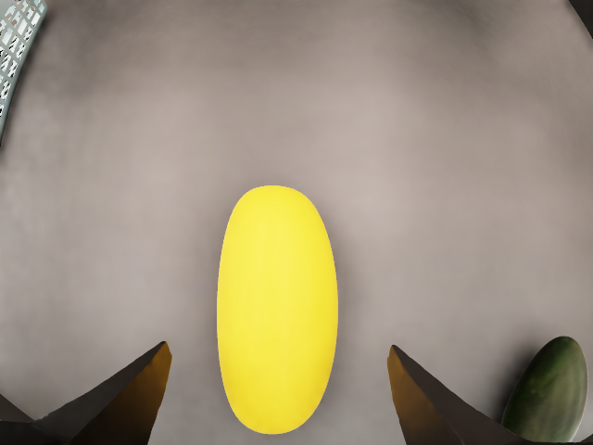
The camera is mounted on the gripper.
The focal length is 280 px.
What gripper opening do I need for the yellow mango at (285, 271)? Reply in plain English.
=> Something like 5.2 cm.
